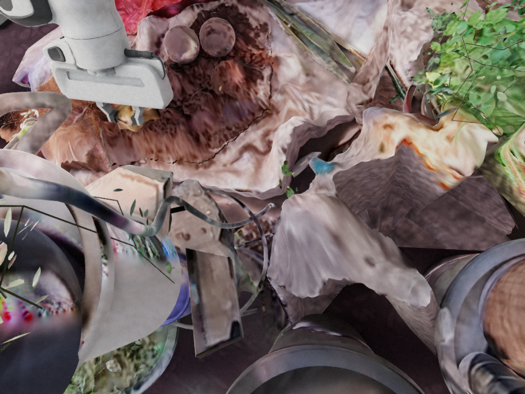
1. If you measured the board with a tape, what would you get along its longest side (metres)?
Roughly 0.097 m.
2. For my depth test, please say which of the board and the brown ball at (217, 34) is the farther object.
The brown ball.
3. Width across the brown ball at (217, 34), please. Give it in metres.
Roughly 0.068 m.
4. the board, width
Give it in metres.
Roughly 0.048 m.
